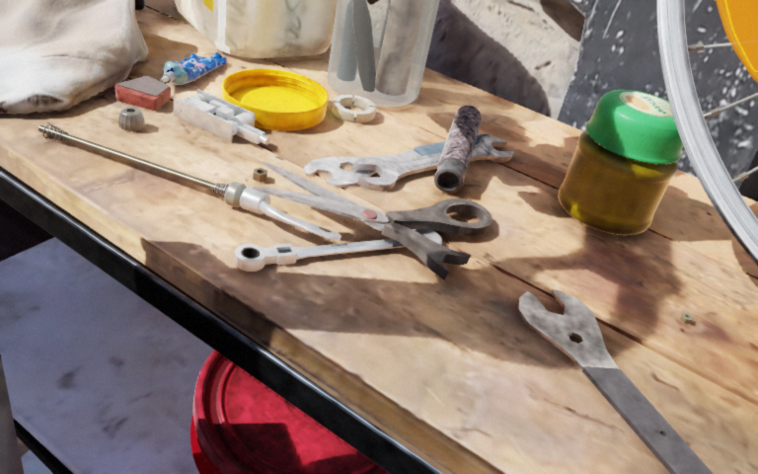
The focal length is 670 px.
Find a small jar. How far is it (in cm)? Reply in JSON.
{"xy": [591, 191], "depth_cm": 49.8}
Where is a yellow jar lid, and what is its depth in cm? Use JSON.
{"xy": [291, 104], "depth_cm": 59.4}
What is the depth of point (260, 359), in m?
0.376
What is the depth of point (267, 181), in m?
0.485
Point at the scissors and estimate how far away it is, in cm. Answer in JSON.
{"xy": [401, 228], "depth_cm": 42.8}
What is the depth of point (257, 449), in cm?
54.3
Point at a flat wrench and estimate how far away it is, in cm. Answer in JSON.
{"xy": [317, 165], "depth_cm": 51.1}
